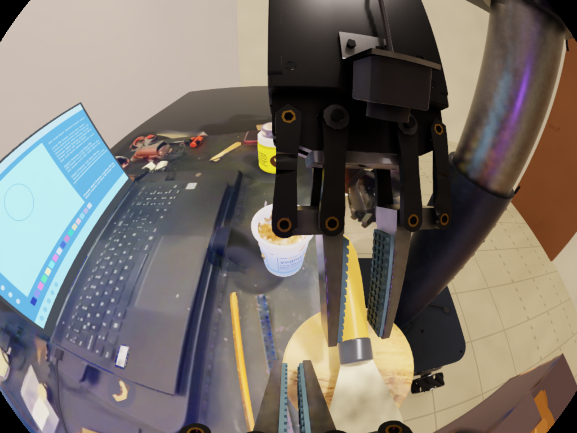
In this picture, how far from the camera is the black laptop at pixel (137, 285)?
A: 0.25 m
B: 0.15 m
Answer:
A
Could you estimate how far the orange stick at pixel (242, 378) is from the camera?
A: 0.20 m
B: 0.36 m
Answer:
A
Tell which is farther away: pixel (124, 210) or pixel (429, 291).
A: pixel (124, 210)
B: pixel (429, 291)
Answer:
B
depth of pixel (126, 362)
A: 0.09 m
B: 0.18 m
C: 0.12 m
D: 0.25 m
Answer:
B
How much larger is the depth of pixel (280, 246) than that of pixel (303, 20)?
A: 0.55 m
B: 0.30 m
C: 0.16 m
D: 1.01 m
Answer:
C
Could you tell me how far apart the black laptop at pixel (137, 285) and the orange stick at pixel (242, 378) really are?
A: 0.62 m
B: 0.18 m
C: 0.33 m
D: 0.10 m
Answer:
B
